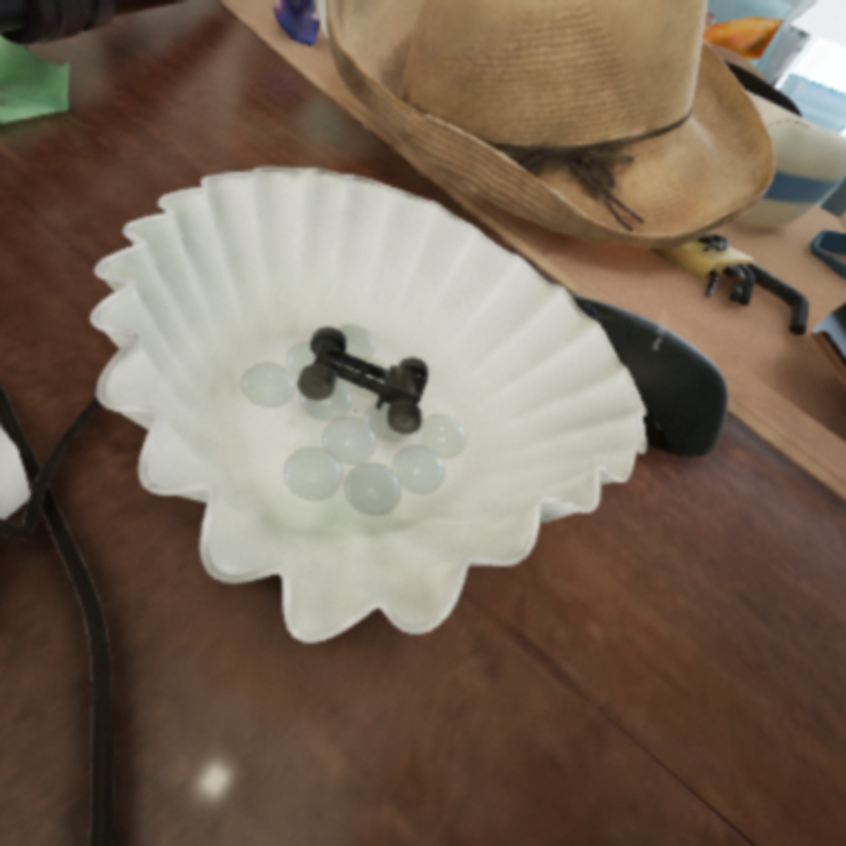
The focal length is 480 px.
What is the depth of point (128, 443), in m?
0.141
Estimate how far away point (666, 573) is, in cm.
16.9
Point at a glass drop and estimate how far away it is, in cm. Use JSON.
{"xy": [426, 476], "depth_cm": 14.9}
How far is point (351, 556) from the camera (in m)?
0.126
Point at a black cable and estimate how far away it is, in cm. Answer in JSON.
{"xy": [100, 756], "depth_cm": 8.7}
